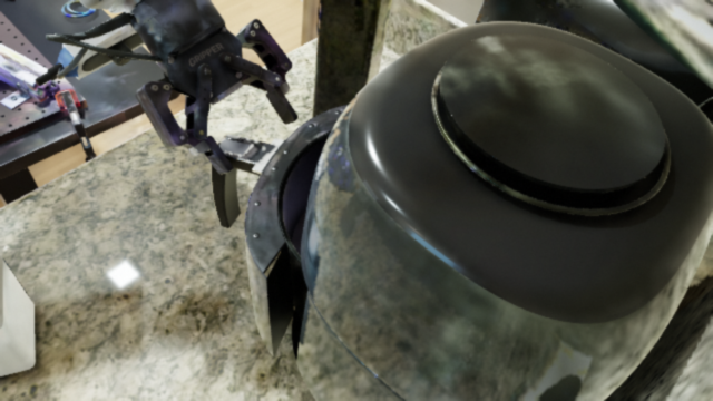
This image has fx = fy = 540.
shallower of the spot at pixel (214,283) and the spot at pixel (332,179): the spot at pixel (332,179)
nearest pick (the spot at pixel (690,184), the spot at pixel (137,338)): the spot at pixel (690,184)
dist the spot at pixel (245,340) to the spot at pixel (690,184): 16.7 in
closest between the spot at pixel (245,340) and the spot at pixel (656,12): the spot at pixel (656,12)
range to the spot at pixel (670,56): 17.9 in
